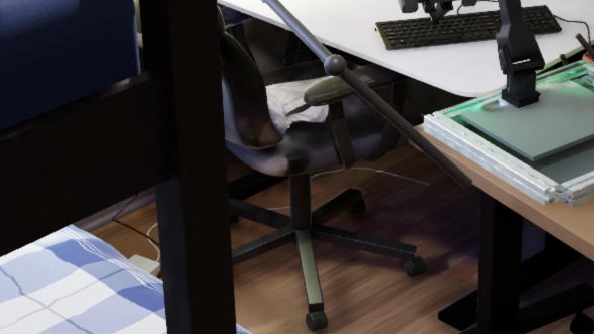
Which is at less depth: the black keyboard at 397,33 or the spot at 338,167? The black keyboard at 397,33.
Find the depth of the spot at 496,321. Roughly is fine. Don't use digits. Thirteen feet.
Tell me the distance from the viewpoint to the spot at 266,198. Roughly is fine. Don't use digits. Sixteen feet.
Please report the distance between the lens and the spot at 445,21. Roughly is fine. Don't use digits. Thirteen feet.
Is it the case that the spot at 41,265 is closer to the camera than the spot at 330,163? (Y/N) Y.
